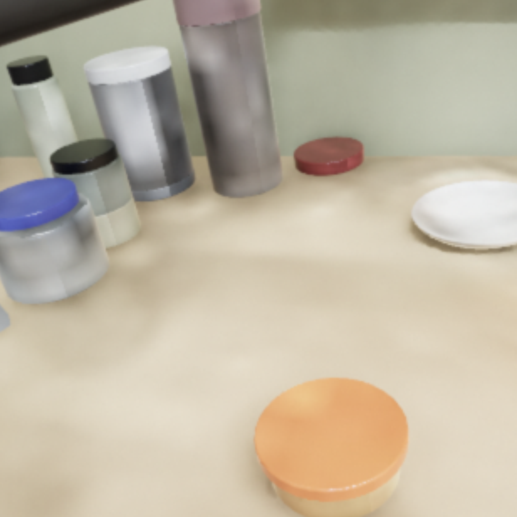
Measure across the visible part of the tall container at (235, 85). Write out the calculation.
Actual size ≈ 7.4 cm
Edge pixels: (193, 94), (270, 78)
Size in the image = √((270 - 193)² + (94 - 78)²) = 79 px
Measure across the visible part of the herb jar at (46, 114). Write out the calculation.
Actual size ≈ 5.0 cm
Edge pixels: (23, 122), (66, 108)
Size in the image = √((66 - 23)² + (122 - 108)²) = 45 px
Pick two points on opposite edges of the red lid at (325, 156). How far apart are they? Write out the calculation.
Actual size ≈ 7.3 cm
Edge pixels: (293, 160), (363, 152)
Size in the image = √((363 - 293)² + (160 - 152)²) = 70 px
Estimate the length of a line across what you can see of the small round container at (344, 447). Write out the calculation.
Actual size ≈ 7.3 cm
Edge pixels: (255, 449), (407, 449)
Size in the image = 407 - 255 = 152 px
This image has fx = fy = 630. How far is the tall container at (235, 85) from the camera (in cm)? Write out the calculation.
Distance from the camera = focal length × actual size / size in the image = 630 × 7.4 / 79 = 59.0 cm
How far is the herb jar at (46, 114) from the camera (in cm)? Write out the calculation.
Distance from the camera = focal length × actual size / size in the image = 630 × 5.0 / 45 = 70.0 cm
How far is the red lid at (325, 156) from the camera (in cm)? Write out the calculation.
Distance from the camera = focal length × actual size / size in the image = 630 × 7.3 / 70 = 65.7 cm
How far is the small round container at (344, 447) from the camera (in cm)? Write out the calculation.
Distance from the camera = focal length × actual size / size in the image = 630 × 7.3 / 152 = 30.3 cm
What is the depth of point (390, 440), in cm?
30.0
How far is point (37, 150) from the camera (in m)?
0.72
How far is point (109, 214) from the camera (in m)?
0.56
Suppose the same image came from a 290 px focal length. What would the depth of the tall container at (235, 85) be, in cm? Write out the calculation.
Distance from the camera = focal length × actual size / size in the image = 290 × 7.4 / 79 = 27.2 cm
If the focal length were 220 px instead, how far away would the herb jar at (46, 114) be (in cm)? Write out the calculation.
Distance from the camera = focal length × actual size / size in the image = 220 × 5.0 / 45 = 24.4 cm
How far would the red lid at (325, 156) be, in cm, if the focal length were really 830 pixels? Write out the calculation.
Distance from the camera = focal length × actual size / size in the image = 830 × 7.3 / 70 = 86.6 cm
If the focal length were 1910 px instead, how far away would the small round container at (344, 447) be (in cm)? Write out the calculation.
Distance from the camera = focal length × actual size / size in the image = 1910 × 7.3 / 152 = 91.7 cm
